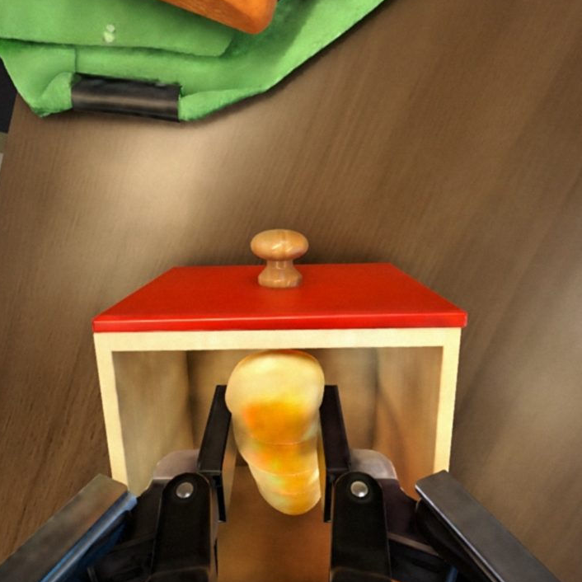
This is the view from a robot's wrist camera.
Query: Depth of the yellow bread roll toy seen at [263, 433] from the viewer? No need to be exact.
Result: Approx. 5 in.
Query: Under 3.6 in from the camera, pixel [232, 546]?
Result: No.
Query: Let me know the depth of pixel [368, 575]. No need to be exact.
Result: Approx. 3 in.
